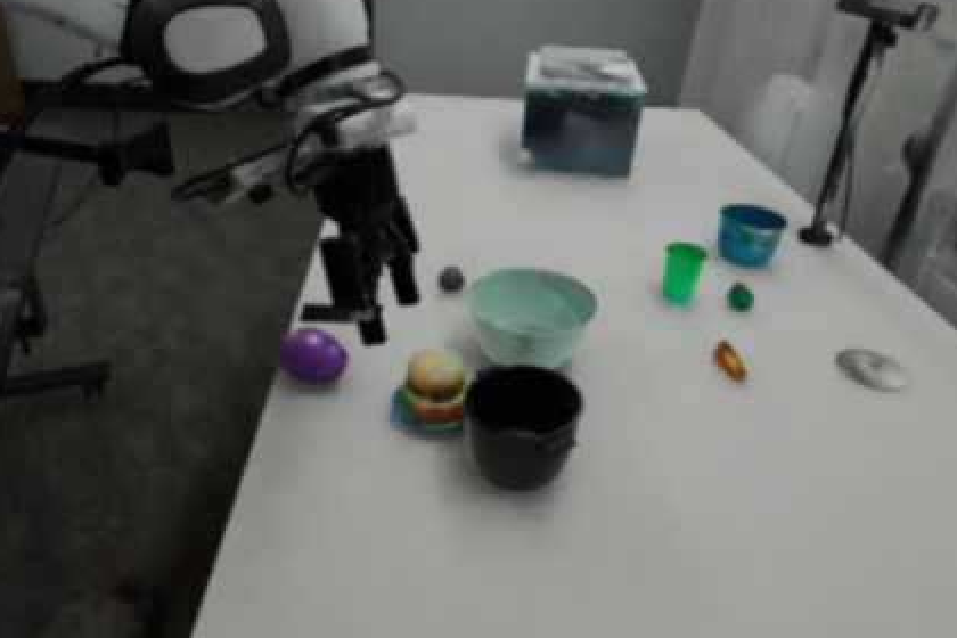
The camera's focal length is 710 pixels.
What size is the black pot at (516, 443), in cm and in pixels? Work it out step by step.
Real span ~ 13.1 cm
Edge pixels: (522, 365), (522, 492)
Span in the image = 492 - 365 = 127 px
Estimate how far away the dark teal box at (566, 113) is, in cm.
143.8
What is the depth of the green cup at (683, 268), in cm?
110.2
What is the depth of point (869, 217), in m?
1.46
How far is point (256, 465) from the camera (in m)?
0.71
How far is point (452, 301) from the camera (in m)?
1.02
